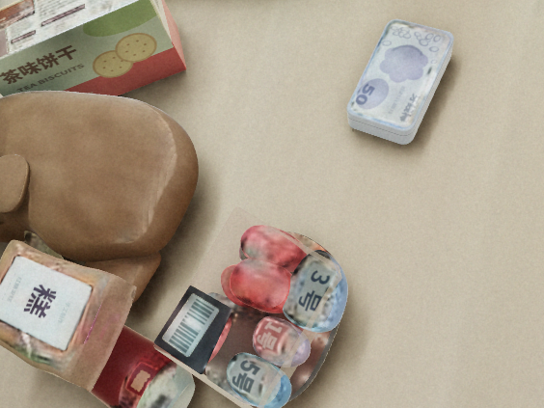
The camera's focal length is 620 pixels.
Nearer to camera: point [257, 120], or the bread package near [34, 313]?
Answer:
bread package near [34, 313]
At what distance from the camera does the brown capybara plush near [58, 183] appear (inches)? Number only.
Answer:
17.4
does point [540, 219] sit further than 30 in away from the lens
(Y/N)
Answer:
N
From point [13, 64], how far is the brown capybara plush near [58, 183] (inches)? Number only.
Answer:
4.5
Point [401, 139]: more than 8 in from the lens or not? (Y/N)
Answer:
Y
